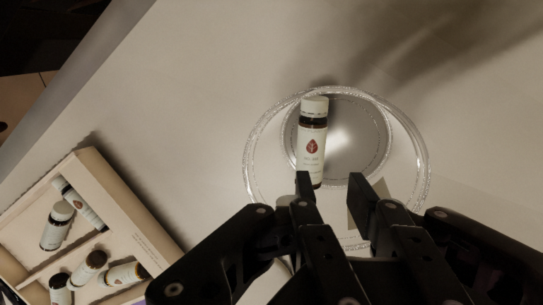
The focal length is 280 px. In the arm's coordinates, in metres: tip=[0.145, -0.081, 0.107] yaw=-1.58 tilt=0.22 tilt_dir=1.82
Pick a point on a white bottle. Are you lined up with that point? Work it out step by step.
White bottle: pixel (313, 143)
Going straight down, the gripper lands at: (332, 140)
Offset right in the picture ≈ -0.014 m
Offset up in the picture ≈ 0.004 m
Picture right, in the arm's axes = (cos(yaw), sin(yaw)) = (cos(-1.58), sin(-1.58)) = (-0.009, -1.000)
Picture up, in the arm's axes = (-sin(yaw), cos(yaw)) = (1.000, -0.009)
Move = offset right × picture right + offset up × picture up = -0.014 × (-0.009, -1.000) + 0.004 × (1.000, -0.009) = (0.004, 0.014) m
Goal = tip + move = (0.145, -0.081) + (0.004, 0.014) = (0.149, -0.067) m
Length of the move = √(0.004² + 0.014²) = 0.015 m
Lined up (within 0.02 m)? 0.015 < 0.02, so yes
